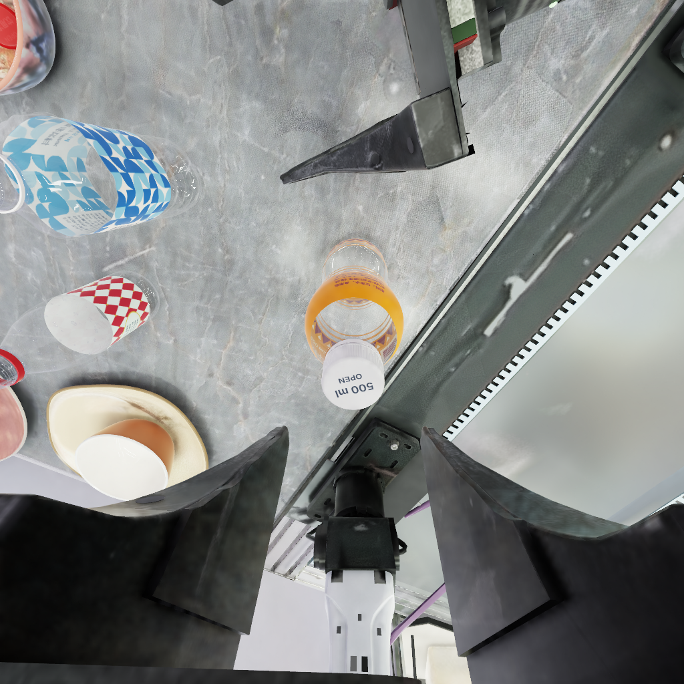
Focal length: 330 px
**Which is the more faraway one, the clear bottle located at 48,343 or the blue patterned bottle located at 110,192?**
clear bottle

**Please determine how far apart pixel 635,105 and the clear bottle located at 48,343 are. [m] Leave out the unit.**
0.512

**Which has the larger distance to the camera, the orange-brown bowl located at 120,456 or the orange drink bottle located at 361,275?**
orange-brown bowl

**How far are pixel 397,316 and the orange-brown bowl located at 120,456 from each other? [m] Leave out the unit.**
0.463

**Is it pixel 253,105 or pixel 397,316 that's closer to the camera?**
pixel 397,316

